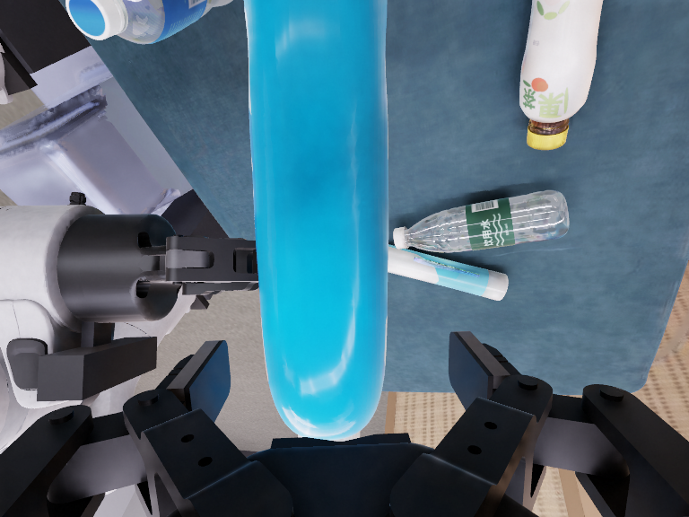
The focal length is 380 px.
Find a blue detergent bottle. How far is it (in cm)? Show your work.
Location: (329, 302)
Endpoints: (254, 220), (388, 218)
Apparent span = √((388 − 254)² + (220 − 218)²) = 134 px
Real span ≈ 5.5 cm
Depth = focal length × real span / apparent span = 380 × 5.5 / 134 = 15.6 cm
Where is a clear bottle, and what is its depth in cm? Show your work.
Location: (460, 223)
Endpoints: (482, 202), (490, 248)
Apparent span = √((490 − 482)² + (248 − 202)²) = 47 px
Real span ≈ 6.4 cm
Depth = focal length × real span / apparent span = 380 × 6.4 / 47 = 51.7 cm
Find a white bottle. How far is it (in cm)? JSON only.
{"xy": [558, 65], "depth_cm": 34.8}
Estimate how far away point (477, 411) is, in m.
0.082
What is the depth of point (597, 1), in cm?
31.9
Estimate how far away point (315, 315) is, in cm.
14.8
